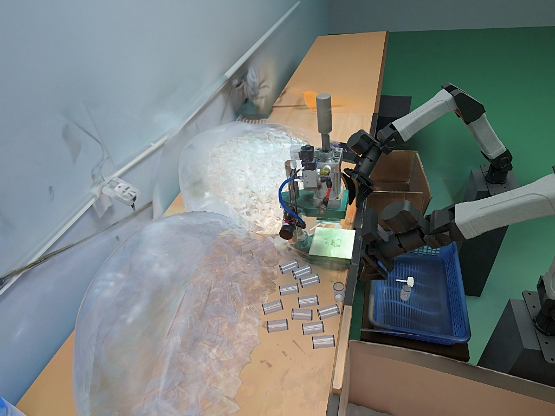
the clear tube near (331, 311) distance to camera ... 923 mm
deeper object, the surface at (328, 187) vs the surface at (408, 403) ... the surface at (408, 403)
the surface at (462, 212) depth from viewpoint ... 712 mm
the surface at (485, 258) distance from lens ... 1450 mm
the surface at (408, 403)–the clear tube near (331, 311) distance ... 469 mm
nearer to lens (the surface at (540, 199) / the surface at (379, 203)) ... the surface at (540, 199)
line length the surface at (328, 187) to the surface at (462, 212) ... 307 mm
